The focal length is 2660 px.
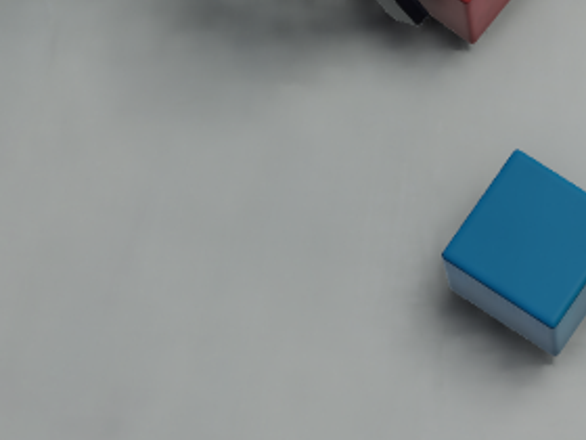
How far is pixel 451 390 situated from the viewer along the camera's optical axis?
1007mm

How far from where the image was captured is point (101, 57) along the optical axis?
106.0 cm

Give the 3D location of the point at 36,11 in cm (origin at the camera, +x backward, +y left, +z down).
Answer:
(-106.9, 10.3, -8.3)

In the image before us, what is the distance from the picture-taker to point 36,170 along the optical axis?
105.1cm

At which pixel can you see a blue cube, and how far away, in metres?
[568, 248], 0.965 metres

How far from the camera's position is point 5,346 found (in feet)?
3.388

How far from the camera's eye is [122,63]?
105.9 centimetres

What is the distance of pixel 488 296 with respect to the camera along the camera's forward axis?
0.980 metres

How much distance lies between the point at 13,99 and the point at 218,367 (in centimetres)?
13.9

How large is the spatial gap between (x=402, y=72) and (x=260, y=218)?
0.264 feet

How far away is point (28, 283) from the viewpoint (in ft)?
3.407

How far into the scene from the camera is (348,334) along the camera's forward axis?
1018 millimetres

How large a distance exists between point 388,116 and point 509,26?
6.0 centimetres

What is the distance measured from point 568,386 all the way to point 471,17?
14.5 centimetres

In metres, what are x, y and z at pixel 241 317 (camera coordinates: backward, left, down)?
(-1.025, 0.020, 0.037)
